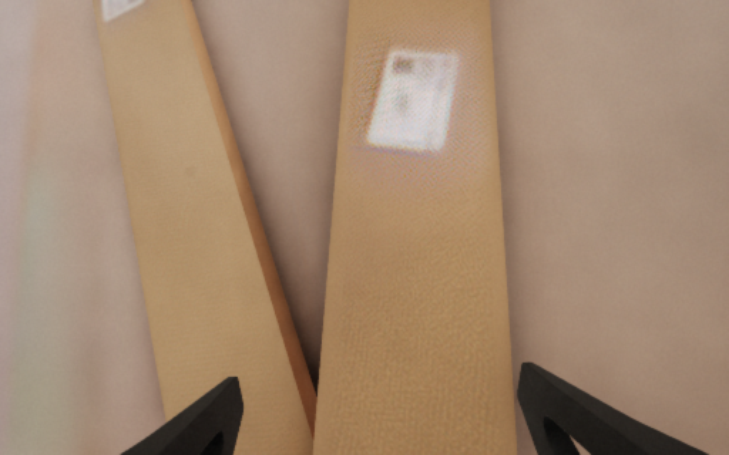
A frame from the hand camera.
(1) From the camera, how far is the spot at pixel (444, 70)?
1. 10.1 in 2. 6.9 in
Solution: 2
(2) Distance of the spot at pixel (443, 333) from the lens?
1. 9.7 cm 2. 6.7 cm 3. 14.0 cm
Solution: 3
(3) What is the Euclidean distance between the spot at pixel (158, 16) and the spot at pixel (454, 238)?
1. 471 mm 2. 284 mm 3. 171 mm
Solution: 2
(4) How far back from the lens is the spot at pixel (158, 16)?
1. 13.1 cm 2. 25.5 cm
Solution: 2
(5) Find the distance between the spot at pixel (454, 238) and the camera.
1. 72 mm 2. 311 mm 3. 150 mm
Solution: 3
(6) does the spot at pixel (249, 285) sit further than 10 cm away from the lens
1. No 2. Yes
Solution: 2
